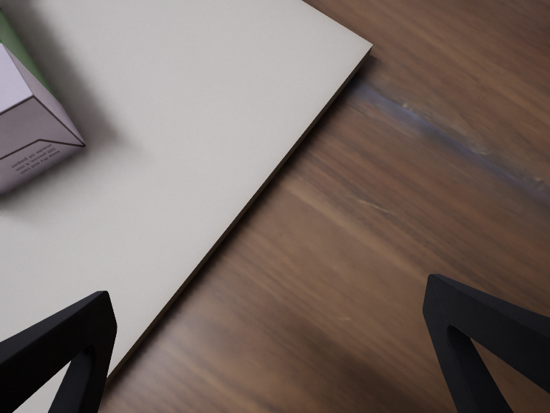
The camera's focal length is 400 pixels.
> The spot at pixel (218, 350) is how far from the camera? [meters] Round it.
Roughly 0.23m from the viewpoint.
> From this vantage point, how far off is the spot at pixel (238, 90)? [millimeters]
Roughly 254mm.
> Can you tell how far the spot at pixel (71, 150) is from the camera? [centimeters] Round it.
Its depth is about 24cm.
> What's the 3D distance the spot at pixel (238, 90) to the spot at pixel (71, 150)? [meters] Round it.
I get 0.11m.
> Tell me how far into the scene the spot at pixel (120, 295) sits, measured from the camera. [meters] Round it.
About 0.22m from the camera.
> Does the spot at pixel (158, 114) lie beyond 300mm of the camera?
Nope
